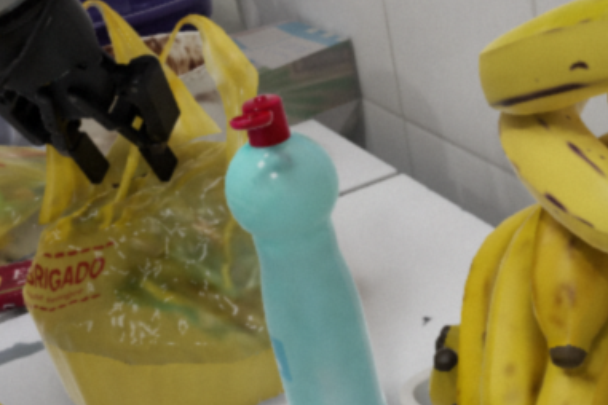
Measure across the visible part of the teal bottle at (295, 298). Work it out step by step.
Actual size ≈ 5.6 cm
Opposite edges: (263, 306), (355, 286)
Size in the image = √((355 − 263)² + (306 − 286)²) = 94 px
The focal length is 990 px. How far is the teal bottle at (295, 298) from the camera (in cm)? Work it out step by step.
Distance = focal length × actual size / size in the image = 990 × 5.6 / 94 = 59.0 cm
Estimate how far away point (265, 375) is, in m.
0.692
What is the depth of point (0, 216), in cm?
100.2
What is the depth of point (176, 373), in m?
0.676
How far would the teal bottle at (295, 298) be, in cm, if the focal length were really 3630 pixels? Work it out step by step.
Distance = focal length × actual size / size in the image = 3630 × 5.6 / 94 = 216.3 cm
